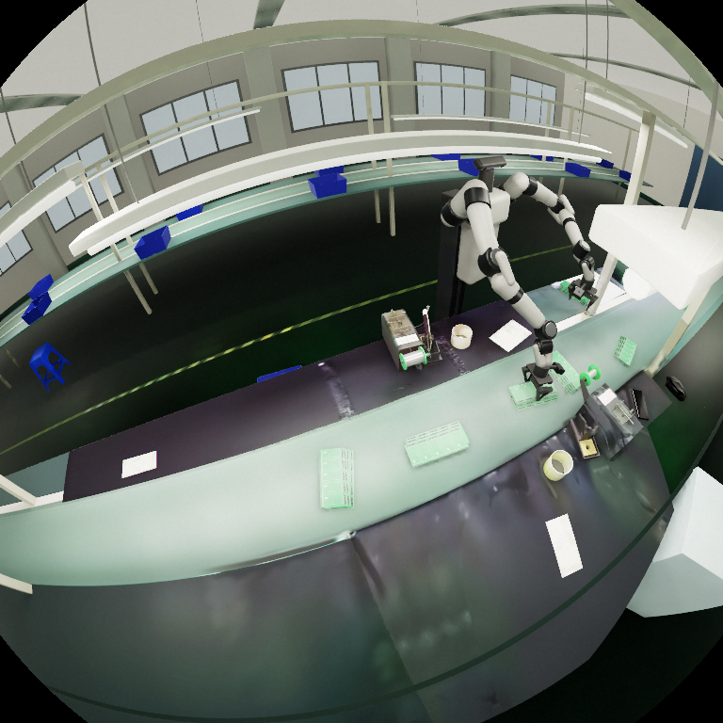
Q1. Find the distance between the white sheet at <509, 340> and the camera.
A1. 122.0 centimetres

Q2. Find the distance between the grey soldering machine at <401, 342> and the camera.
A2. 109.9 centimetres

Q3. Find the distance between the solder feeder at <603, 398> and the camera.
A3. 81.7 centimetres

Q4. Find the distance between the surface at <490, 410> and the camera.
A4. 102.3 centimetres

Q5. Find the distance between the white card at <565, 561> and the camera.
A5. 63.7 centimetres

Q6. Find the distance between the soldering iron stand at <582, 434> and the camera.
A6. 86.2 centimetres

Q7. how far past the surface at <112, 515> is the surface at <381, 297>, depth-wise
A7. 185.8 centimetres

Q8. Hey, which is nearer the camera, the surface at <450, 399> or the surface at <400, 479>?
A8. the surface at <400, 479>

